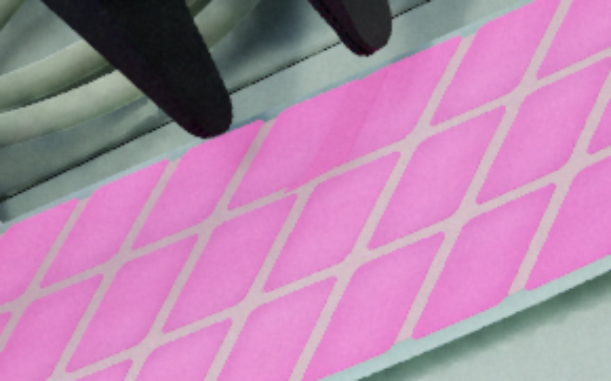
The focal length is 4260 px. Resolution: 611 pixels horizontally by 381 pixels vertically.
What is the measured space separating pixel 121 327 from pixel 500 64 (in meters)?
0.05

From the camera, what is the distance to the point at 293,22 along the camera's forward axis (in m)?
0.53

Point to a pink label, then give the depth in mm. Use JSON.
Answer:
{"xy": [359, 108], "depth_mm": 476}

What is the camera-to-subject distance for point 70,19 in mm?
475

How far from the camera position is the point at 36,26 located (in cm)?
60.6

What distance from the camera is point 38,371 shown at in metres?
0.48

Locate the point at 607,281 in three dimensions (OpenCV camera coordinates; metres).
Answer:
(0.029, 0.009, 0.406)

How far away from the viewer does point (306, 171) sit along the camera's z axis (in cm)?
47.2

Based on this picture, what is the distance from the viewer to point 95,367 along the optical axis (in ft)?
1.54

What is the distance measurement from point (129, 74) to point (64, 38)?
116 mm

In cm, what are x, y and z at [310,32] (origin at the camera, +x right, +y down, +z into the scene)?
(0.1, -1.9, 52.2)

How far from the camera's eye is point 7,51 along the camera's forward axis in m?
0.61

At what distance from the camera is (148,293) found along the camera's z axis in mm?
474
